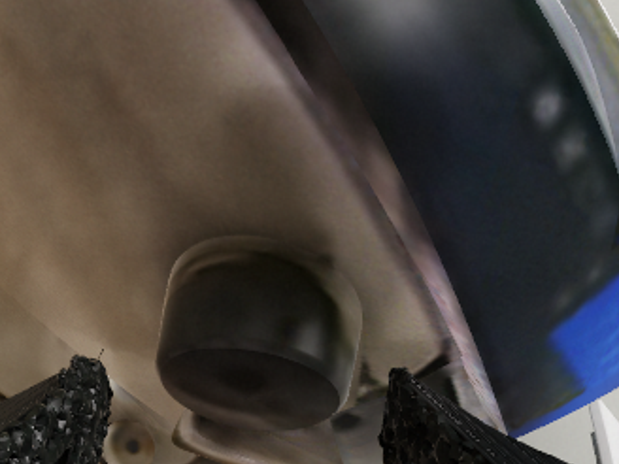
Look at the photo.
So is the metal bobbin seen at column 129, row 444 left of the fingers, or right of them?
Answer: Left.
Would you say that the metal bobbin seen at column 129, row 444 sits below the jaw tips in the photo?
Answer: Yes.
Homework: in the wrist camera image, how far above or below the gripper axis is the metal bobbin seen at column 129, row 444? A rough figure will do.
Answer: 7 centimeters down.
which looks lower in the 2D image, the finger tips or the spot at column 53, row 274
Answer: The finger tips.
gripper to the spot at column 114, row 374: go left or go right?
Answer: Left.
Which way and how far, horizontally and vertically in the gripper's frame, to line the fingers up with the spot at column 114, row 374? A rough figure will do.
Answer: 6 centimeters left / 5 centimeters down.
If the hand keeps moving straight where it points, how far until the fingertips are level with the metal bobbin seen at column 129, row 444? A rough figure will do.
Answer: 4 centimeters.
